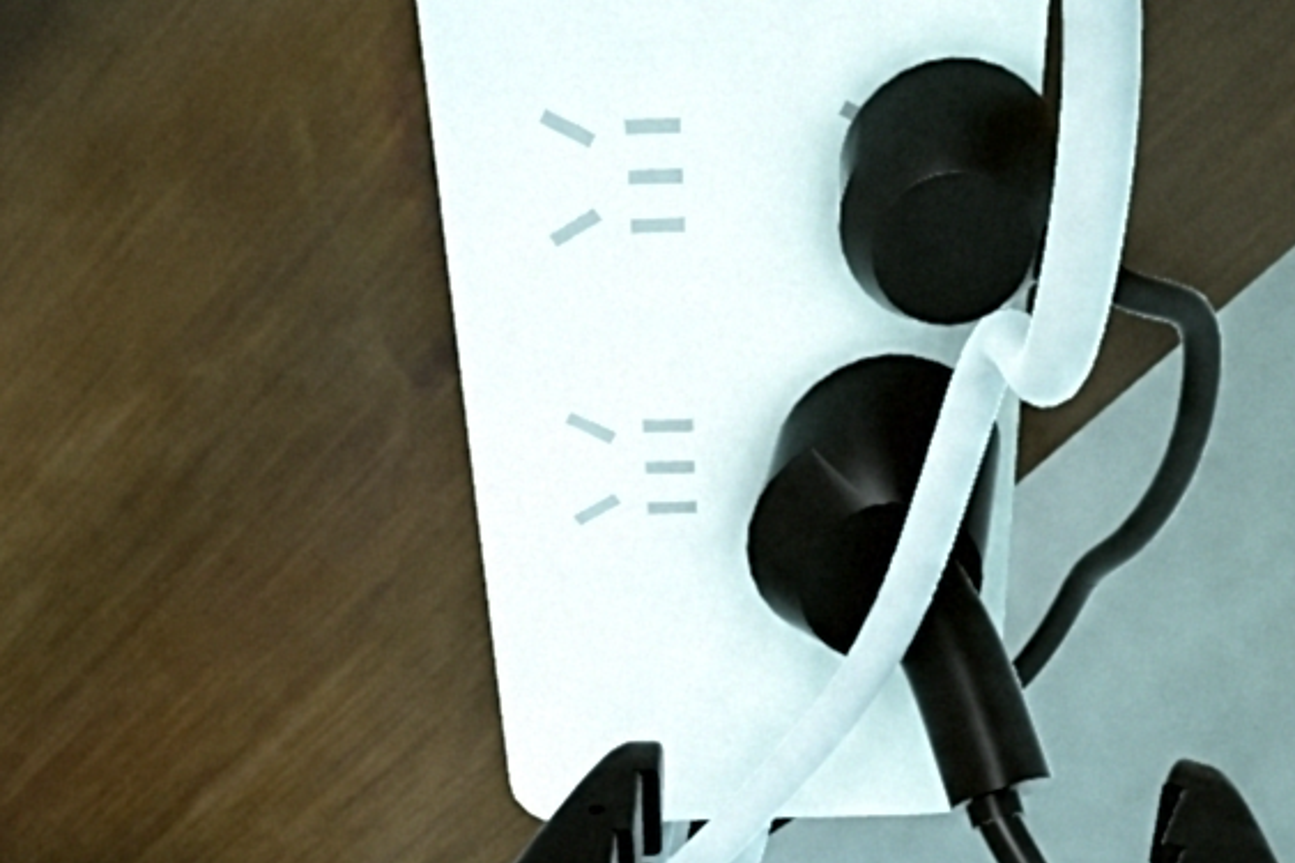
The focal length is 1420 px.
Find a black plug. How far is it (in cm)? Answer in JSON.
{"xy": [944, 176], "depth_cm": 16.4}
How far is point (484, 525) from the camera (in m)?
0.200
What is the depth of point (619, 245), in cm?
18.2
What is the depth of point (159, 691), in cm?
24.5
